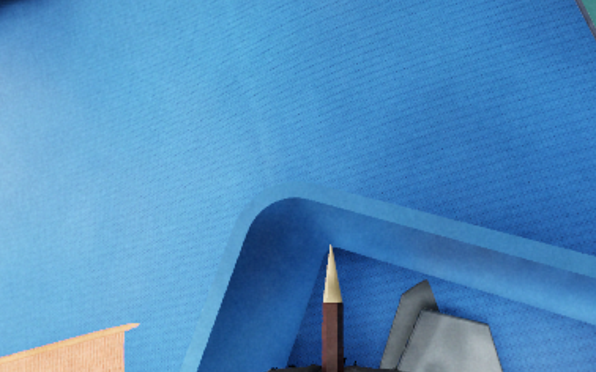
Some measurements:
Of the surface at (502, 130) and the blue bin at (260, 281), the one nearer the lens is the blue bin at (260, 281).
Looking through the camera, the pencil at (330, 319) is about 96 millimetres away.
The surface at (24, 245) is at a depth of 226 millimetres.
In camera coordinates, the surface at (317, 30) has a depth of 192 millimetres.
In the real scene, the blue bin at (260, 281) and the pencil at (330, 319) are separated by 28 millimetres, point to point.
